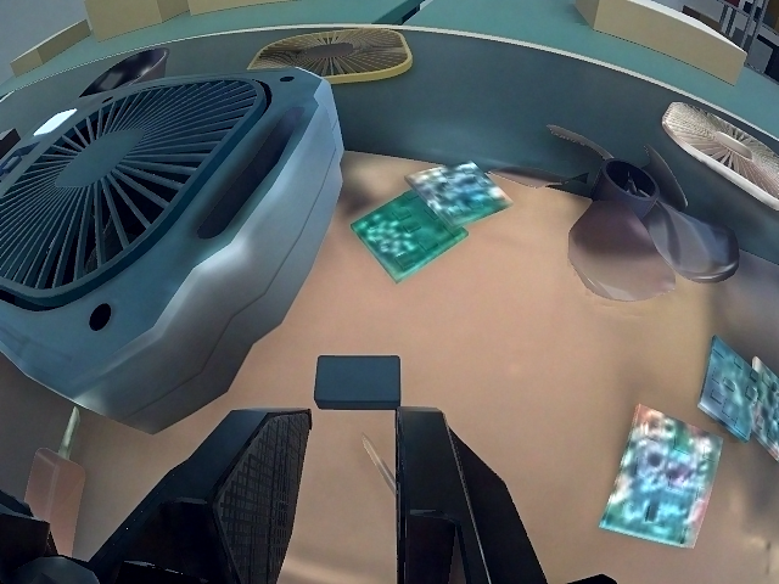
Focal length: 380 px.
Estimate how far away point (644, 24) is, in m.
0.419
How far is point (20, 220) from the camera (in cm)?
11.4
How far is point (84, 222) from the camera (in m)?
0.109
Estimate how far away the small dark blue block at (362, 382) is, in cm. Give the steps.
True size ≈ 2.0 cm
Edge pixels: (315, 382), (400, 382)
Size in the image = 400 - 315 = 85 px
Depth = focal length * true size / size in the image = 380 * 2.0 / 85 = 8.9 cm
